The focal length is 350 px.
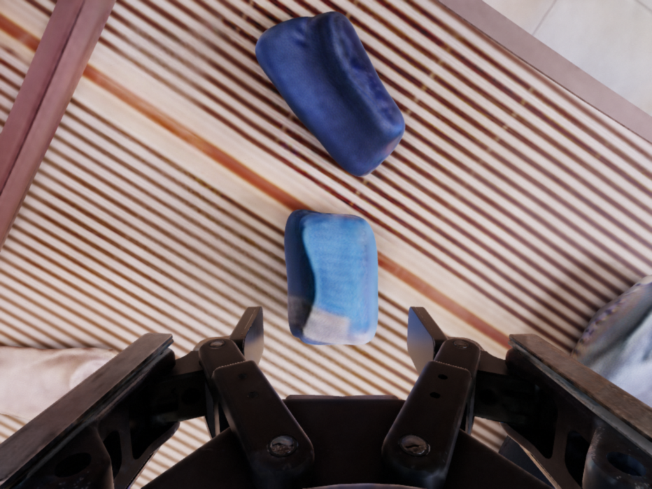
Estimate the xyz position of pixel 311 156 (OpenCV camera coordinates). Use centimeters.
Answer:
(-0.9, -5.5, 22.1)

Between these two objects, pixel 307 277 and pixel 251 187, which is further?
pixel 251 187

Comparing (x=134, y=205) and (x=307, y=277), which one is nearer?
(x=307, y=277)

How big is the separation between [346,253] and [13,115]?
22.0 cm

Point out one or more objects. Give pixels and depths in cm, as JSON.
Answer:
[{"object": "navy blue rolled socks", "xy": [337, 113], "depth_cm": 18.0}, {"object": "bright blue rolled socks", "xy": [346, 302], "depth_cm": 19.3}]

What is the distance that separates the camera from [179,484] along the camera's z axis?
0.07m

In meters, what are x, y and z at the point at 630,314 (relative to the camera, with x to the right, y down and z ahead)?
(0.182, 0.042, 0.211)

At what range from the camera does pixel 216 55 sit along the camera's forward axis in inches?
8.28

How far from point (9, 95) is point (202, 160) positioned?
123 mm

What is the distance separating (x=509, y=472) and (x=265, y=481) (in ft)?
0.15

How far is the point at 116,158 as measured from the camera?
223 mm

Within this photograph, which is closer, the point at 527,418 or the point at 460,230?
the point at 527,418

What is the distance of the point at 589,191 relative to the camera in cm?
22.3

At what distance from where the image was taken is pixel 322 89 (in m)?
0.18

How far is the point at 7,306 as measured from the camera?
9.57 inches

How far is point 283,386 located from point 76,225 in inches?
6.92

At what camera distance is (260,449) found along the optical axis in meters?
0.07

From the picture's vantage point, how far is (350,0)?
204 millimetres
